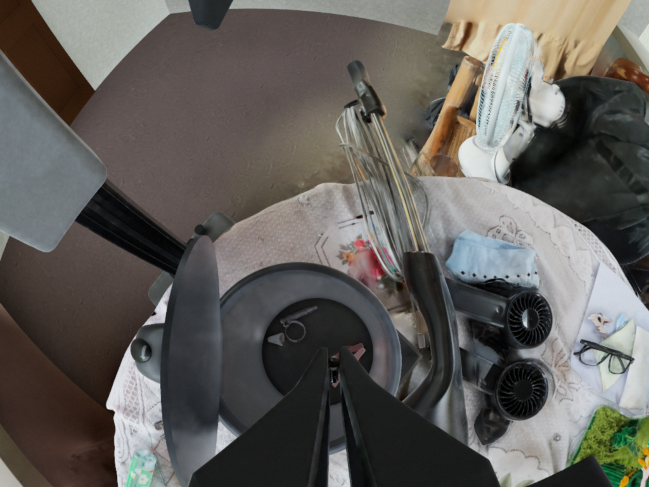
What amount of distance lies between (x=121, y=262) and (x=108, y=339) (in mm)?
398

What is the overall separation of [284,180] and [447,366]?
1.245m

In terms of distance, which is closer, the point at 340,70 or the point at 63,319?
the point at 63,319

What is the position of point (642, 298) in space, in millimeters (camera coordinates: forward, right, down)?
(592, 1088, 187)

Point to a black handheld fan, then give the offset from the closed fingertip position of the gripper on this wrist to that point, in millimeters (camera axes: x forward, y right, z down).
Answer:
[531,312], offset (225, 278, 50)

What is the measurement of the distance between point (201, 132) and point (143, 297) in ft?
3.137

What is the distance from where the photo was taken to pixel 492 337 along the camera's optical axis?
361mm

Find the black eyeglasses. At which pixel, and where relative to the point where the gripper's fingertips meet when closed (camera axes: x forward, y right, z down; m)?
(589, 350), offset (0.222, 0.428, 0.131)

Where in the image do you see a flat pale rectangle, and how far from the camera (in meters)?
[641,344], 0.312 meters

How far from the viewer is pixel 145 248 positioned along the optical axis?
68.7cm

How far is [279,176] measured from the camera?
1409 millimetres

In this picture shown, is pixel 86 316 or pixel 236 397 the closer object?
pixel 236 397

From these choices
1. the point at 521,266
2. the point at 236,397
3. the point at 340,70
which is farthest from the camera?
the point at 340,70

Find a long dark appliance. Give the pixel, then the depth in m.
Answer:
(432,394), 0.264 m

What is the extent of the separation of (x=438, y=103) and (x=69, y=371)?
247.7 cm

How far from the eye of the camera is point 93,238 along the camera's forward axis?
1341 mm

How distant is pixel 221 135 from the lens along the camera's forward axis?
1516mm

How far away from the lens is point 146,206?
1.388m

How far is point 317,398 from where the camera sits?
2.54 inches

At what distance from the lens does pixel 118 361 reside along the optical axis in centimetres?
112.5

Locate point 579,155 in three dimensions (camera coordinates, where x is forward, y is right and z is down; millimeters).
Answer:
(720, 859, -298)
